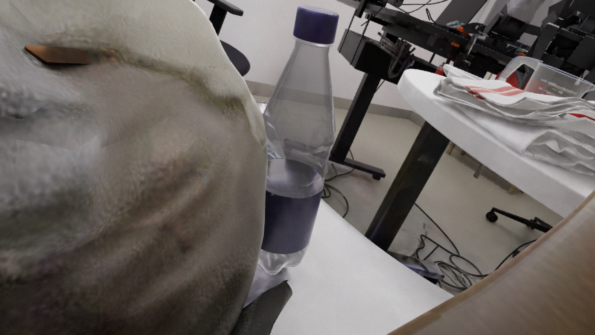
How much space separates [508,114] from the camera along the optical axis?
1.244 feet

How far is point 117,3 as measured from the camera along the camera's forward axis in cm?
17.1

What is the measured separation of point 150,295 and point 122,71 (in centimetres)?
10.0

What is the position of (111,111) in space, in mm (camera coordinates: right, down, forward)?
(-72, -22, 149)

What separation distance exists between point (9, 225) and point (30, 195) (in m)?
0.01

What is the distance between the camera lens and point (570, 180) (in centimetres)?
34.4

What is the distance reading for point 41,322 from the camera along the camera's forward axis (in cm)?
13.8

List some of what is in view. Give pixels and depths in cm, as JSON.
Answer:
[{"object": "white towel", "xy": [541, 107], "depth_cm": 37.2}, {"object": "white cloth", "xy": [552, 145], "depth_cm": 39.2}, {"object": "office chair", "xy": [533, 224], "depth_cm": 220.2}]

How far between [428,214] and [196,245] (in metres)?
2.07

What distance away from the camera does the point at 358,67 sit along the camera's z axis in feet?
4.91

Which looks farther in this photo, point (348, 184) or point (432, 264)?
point (348, 184)

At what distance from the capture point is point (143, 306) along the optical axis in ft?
0.57

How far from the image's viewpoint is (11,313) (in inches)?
5.06

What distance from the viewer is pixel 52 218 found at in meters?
0.12

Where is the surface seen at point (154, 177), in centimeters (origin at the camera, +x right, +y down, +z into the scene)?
(-6.1, 0.4, 16.3)

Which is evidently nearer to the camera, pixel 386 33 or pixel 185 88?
pixel 185 88

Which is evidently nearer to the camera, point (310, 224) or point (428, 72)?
point (310, 224)

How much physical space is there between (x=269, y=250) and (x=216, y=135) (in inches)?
6.62
